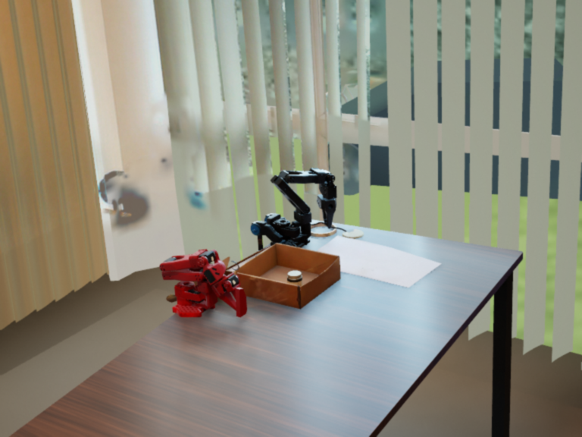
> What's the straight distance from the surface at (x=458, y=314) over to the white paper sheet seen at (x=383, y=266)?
Roughly 0.36 metres
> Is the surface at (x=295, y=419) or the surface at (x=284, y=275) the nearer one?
The surface at (x=295, y=419)
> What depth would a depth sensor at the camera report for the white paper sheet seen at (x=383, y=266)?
Roughly 3.14 metres
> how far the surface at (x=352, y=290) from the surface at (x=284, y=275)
Roughly 0.22 metres
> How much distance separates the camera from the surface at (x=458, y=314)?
Roughly 2.85 metres
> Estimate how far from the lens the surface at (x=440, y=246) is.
Roughly 3.26 metres
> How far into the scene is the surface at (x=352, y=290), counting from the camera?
Roughly 3.01 metres
